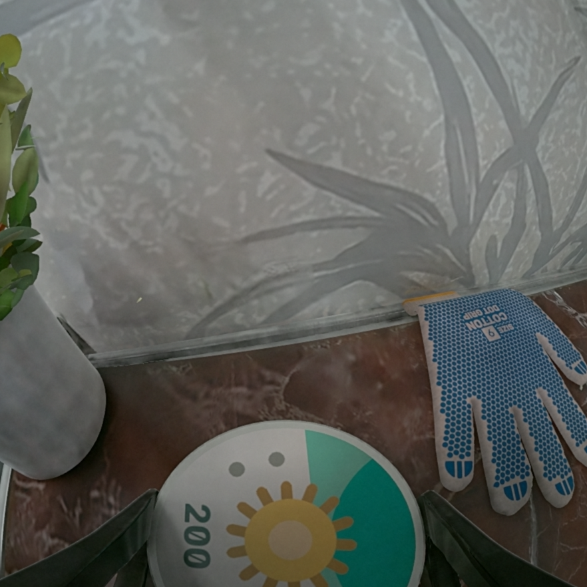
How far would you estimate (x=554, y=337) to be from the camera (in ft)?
0.629

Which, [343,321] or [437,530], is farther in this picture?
[343,321]

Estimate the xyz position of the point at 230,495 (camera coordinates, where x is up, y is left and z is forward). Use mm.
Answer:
(-60, 19, 80)

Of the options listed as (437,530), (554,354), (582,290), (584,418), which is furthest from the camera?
(582,290)

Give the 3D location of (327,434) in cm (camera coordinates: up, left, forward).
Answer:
(-4.5, -1.1, 9.5)

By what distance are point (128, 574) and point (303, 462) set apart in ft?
0.222

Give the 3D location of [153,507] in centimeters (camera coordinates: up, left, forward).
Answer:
(-6.5, 4.2, 7.5)

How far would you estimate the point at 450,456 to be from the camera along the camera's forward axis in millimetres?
143

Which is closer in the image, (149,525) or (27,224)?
(149,525)

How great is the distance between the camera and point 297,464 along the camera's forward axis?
0.287 ft

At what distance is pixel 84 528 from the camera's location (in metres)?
0.117

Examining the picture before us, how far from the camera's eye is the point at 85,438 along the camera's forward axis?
0.145 m

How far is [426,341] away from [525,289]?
0.741ft

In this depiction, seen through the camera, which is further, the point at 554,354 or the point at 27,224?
the point at 554,354

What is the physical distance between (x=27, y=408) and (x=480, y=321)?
0.946ft

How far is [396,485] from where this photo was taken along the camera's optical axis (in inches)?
3.19

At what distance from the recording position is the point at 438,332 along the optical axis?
0.206 meters

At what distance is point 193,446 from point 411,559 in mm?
133

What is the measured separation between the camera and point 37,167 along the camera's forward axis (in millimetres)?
93

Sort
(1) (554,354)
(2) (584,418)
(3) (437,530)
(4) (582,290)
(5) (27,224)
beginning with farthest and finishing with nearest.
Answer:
(4) (582,290) > (1) (554,354) > (2) (584,418) > (5) (27,224) > (3) (437,530)

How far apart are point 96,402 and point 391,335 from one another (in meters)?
0.200

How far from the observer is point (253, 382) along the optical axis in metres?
0.192

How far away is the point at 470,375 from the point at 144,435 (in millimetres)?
207
